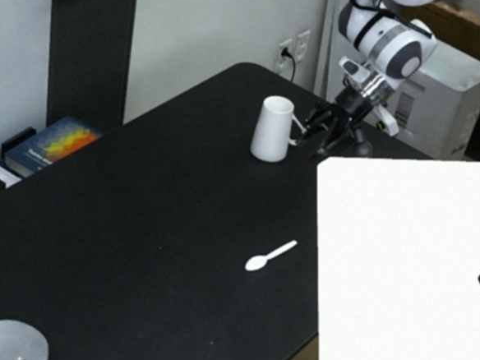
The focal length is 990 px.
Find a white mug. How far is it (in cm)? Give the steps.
Pixel: (271, 150)
Edge pixels: (269, 161), (288, 100)
Span in the image = √((288 − 269)² + (161 − 100)²) = 64 px
Physical span ≈ 14.5 cm
Depth = focal length × physical span ÷ span in the image = 990 × 14.5 ÷ 64 = 224.3 cm
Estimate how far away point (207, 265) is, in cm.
197.5
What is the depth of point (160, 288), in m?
1.91
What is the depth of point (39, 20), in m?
2.49
